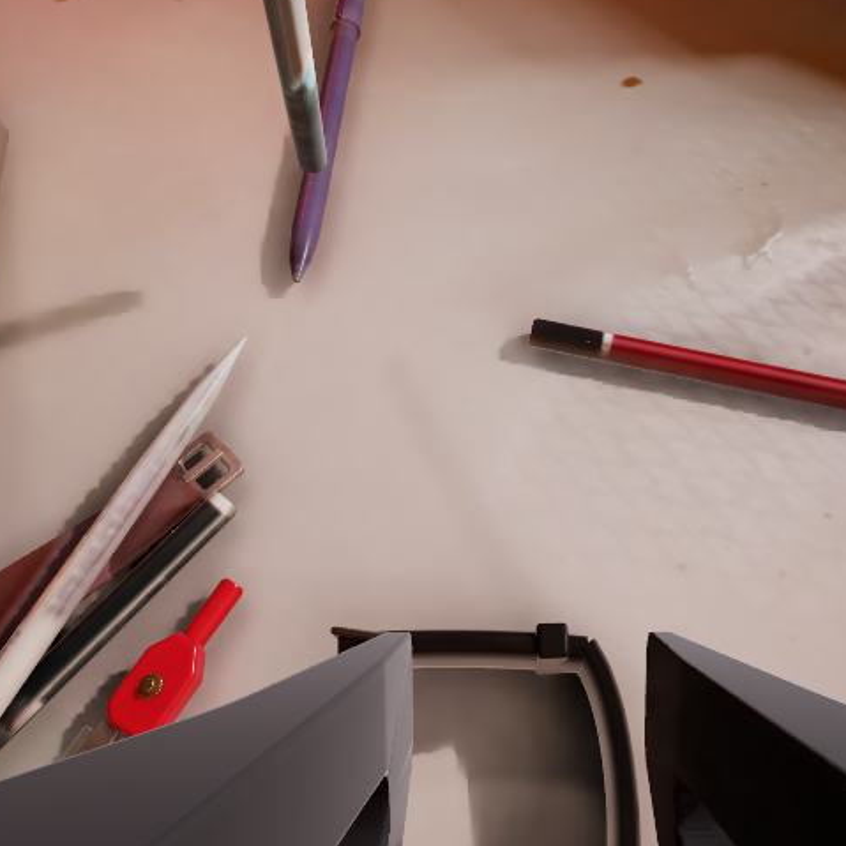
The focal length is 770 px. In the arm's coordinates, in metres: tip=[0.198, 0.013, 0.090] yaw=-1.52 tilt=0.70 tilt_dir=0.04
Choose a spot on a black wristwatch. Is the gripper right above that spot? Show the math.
Black wristwatch: at (551, 638)
Where the gripper would land: (519, 762)
Offset right in the image: about 0.007 m
Offset up in the image: about 0.022 m
Image right, in the arm's axes = (cos(yaw), sin(yaw)) = (cos(-1.52), sin(-1.52)) = (0.051, -0.999)
Image up, in the arm's axes = (-sin(yaw), cos(yaw)) = (0.999, 0.051)
Move = offset right * image right + offset up * image up = 0.007 * (0.051, -0.999) + 0.022 * (0.999, 0.051) = (0.022, -0.006) m
New position = tip + move = (0.198, 0.013) + (0.022, -0.006) = (0.220, 0.007) m
Length of the move = sqrt(0.022^2 + (-0.006)^2) = 0.023 m
Lined up (within 0.02 m)? 0.023 >= 0.02, so no
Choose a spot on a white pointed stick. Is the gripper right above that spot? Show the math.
White pointed stick: at (23, 643)
Where the gripper would land: (519, 762)
Offset right in the image: about -0.110 m
Offset up in the image: about 0.023 m
Image right, in the arm's axes = (cos(yaw), sin(yaw)) = (cos(-1.52), sin(-1.52)) = (0.051, -0.999)
Image up, in the arm's axes = (-sin(yaw), cos(yaw)) = (0.999, 0.051)
Move = offset right * image right + offset up * image up = -0.110 * (0.051, -0.999) + 0.023 * (0.999, 0.051) = (0.017, 0.111) m
New position = tip + move = (0.198, 0.013) + (0.017, 0.111) = (0.215, 0.124) m
Length of the move = sqrt(0.017^2 + 0.111^2) = 0.112 m
Lined up (within 0.02 m)? 0.112 >= 0.02, so no
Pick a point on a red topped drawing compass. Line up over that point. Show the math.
Red topped drawing compass: at (145, 703)
Where the gripper would land: (519, 762)
Offset right in the image: about -0.084 m
Offset up in the image: about 0.011 m
Image right, in the arm's axes = (cos(yaw), sin(yaw)) = (cos(-1.52), sin(-1.52)) = (0.051, -0.999)
Image up, in the arm's axes = (-sin(yaw), cos(yaw)) = (0.999, 0.051)
Move = offset right * image right + offset up * image up = -0.084 * (0.051, -0.999) + 0.011 * (0.999, 0.051) = (0.007, 0.084) m
New position = tip + move = (0.198, 0.013) + (0.007, 0.084) = (0.205, 0.097) m
Length of the move = sqrt(0.007^2 + 0.084^2) = 0.084 m
Lined up before the move (within 0.02 m)? 0.084 >= 0.02, so no
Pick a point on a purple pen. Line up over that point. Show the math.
Purple pen: at (309, 196)
Where the gripper would land: (519, 762)
Offset right in the image: about -0.068 m
Offset up in the image: about 0.162 m
Image right, in the arm's axes = (cos(yaw), sin(yaw)) = (cos(-1.52), sin(-1.52)) = (0.051, -0.999)
Image up, in the arm's axes = (-sin(yaw), cos(yaw)) = (0.999, 0.051)
Move = offset right * image right + offset up * image up = -0.068 * (0.051, -0.999) + 0.162 * (0.999, 0.051) = (0.158, 0.076) m
New position = tip + move = (0.198, 0.013) + (0.158, 0.076) = (0.356, 0.089) m
Length of the move = sqrt(0.158^2 + 0.076^2) = 0.175 m
Lined up before the move (within 0.02 m)? 0.175 >= 0.02, so no
